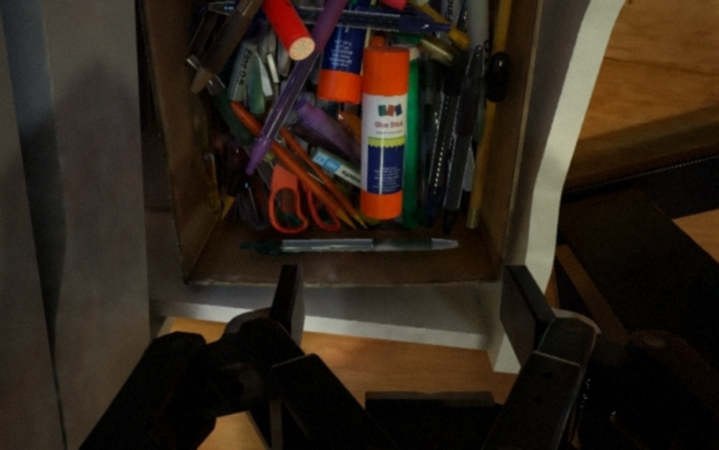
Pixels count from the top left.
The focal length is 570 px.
Right now, the pencil located at [491, 109] is 0.180 m from the gripper tips.
The off-center distance of the purple pen located at [327, 19] from the gripper centerline is 0.033 m left.
In its own frame, the gripper should go toward the spot at pixel [194, 289] by 0.121 m left and 0.082 m down.
To bring the jaws onto the purple pen located at [327, 19] vertically in the wrist view, the gripper should travel 0.080 m up.
The remaining forward travel before the fingers are even with the spot at pixel [322, 232] is 0.200 m.
The axial distance from the jaws to the purple pen located at [327, 19] is 0.156 m.
The gripper's remaining advance to be level with the spot at pixel [194, 289] is 0.143 m.
